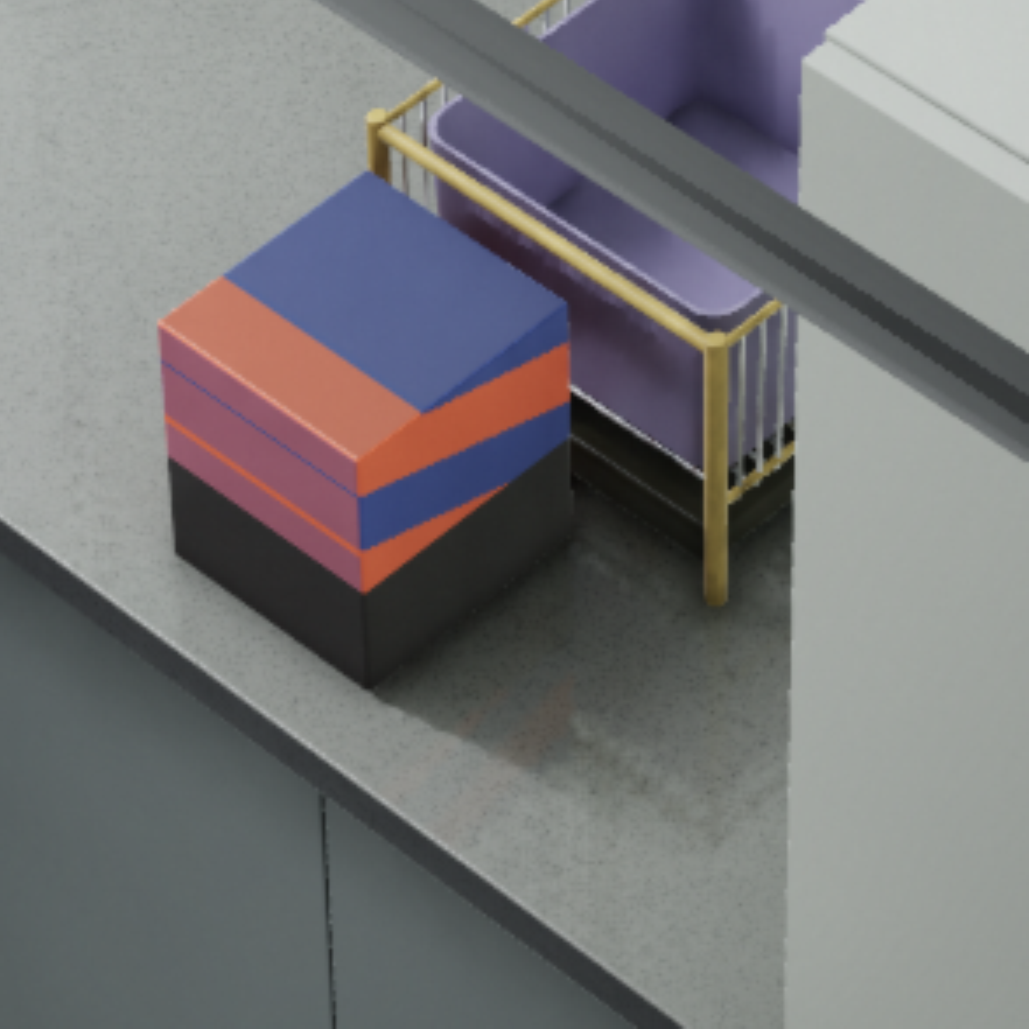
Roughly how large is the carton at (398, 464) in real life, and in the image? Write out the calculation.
Actual span ≈ 26.2 cm
Endpoints: (241, 261), (496, 591)
Apparent span = √((496 − 241)² + (591 − 261)²) = 417 px
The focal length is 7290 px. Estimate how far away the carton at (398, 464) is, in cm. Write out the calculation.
Distance from the camera = focal length × actual span ÷ apparent span = 7290 × 26.2 ÷ 417 = 458.0 cm
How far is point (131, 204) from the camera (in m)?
4.720
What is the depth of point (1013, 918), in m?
3.811
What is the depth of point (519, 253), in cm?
443.5
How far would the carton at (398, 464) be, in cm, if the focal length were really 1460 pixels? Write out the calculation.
Distance from the camera = focal length × actual span ÷ apparent span = 1460 × 26.2 ÷ 417 = 91.7 cm
